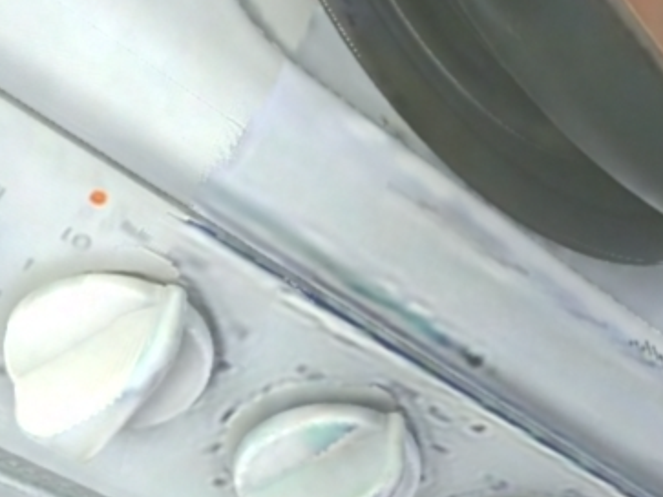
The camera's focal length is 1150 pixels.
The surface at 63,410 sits twenty-six centimetres from the camera.
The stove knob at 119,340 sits twenty-six centimetres from the camera.
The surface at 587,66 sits twenty-four centimetres from the camera.
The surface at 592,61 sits twenty-four centimetres from the camera.
